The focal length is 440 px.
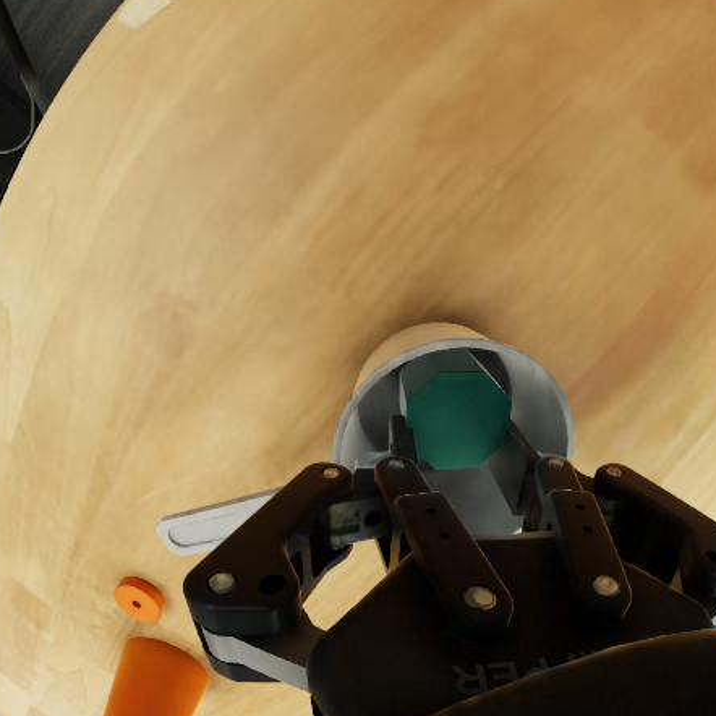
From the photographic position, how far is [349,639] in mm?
62

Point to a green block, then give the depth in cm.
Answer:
(444, 389), 14.4 cm

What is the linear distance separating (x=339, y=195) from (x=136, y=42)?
0.134m

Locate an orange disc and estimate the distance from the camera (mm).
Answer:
[153,601], 231 mm

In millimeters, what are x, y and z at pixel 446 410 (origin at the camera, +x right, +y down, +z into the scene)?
(30, 18, 146)

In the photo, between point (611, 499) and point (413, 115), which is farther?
point (413, 115)

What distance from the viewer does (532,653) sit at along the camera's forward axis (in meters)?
0.056

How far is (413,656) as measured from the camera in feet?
0.190

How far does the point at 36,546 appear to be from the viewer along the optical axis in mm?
238

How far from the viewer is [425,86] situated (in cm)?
16.3

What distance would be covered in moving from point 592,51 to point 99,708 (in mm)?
673

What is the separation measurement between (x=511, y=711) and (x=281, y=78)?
21.2 cm

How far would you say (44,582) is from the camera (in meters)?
0.248

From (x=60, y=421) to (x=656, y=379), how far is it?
331 millimetres

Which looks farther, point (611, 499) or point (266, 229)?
point (266, 229)

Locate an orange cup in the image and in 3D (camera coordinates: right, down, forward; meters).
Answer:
(164,682), at (-0.143, 0.224, 0.226)

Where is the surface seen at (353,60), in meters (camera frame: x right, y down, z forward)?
(-0.003, -0.131, 0.161)

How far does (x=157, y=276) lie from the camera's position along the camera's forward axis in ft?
0.617

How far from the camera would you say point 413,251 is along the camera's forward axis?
0.183m

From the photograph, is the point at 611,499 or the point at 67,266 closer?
the point at 611,499
